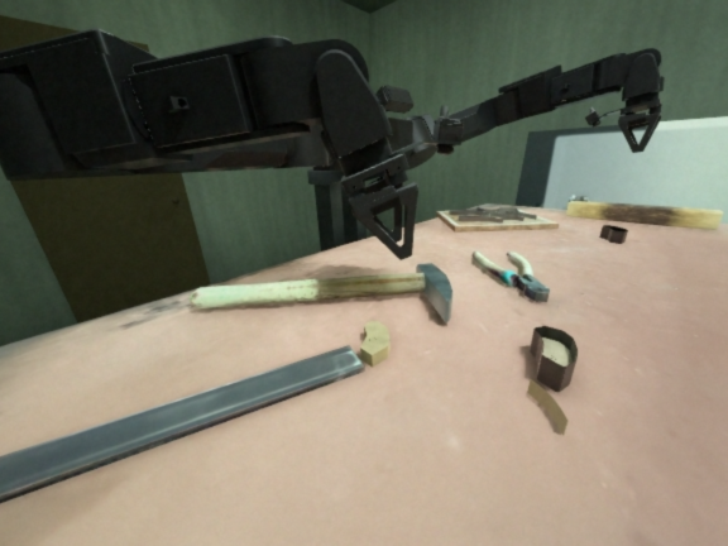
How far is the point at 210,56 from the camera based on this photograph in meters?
0.262

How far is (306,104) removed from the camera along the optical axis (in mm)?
265

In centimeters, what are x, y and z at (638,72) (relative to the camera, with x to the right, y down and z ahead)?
(61.1, -44.0, 61.1)

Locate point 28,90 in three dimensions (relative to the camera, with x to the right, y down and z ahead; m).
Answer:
(-0.311, -0.170, 0.282)

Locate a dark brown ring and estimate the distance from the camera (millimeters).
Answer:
(549, 373), 211 millimeters

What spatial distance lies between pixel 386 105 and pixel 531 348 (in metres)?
0.564

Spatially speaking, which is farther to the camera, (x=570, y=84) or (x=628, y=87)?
(x=570, y=84)

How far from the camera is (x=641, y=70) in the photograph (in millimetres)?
607

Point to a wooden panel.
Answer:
(525, 220)

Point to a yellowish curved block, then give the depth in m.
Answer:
[378,350], 0.248 m

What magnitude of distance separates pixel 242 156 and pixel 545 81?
0.812 m

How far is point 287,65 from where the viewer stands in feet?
0.832

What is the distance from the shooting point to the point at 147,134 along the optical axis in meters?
0.288

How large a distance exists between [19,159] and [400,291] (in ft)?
1.335

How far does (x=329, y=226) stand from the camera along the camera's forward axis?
83.6 cm

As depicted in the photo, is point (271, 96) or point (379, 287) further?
point (379, 287)

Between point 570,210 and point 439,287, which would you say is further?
point 570,210

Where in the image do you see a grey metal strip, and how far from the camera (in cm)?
(144,430), 19.6 cm

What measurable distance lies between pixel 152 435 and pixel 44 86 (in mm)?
323

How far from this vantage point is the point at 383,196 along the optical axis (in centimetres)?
27.1

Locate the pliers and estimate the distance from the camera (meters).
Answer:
[530, 281], 0.365 meters

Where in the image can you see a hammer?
(236, 296)

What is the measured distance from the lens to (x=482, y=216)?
0.723 metres
